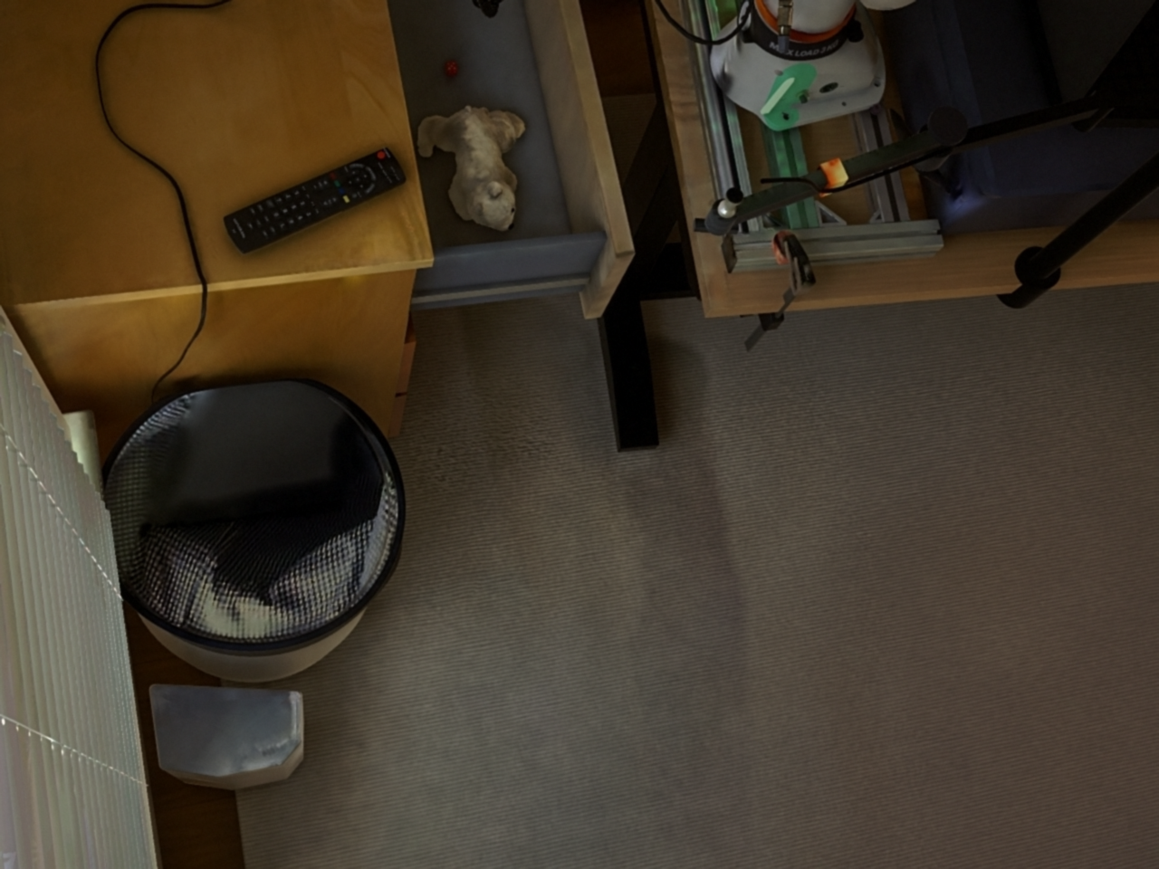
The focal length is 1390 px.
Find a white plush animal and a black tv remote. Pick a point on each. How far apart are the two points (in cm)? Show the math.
White plush animal: at (494, 182), depth ≈ 180.8 cm
Black tv remote: at (279, 225), depth ≈ 156.3 cm
Gap in the image plane ≈ 24.5 cm
Depth gap = 180.8 - 156.3 = 24.5 cm
Total distance = sqrt(gap in the image plane^2 + depth gap^2) = sqrt(24.5^2 + 24.5^2) = 34.6 cm
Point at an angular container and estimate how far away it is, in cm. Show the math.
Location: (259, 747)
Edges: (154, 735), (303, 742)
Size in pixels = sqrt((303 - 154)^2 + (742 - 735)^2) = 149 px
Real size ≈ 19.0 cm
Depth = focal length * real size / size in pixels = 1390 * 19.0 / 149 = 177.2 cm
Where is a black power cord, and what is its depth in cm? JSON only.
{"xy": [191, 5], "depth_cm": 164.7}
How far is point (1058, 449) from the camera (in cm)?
256.6
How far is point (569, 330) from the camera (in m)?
2.46
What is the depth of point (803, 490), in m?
2.45
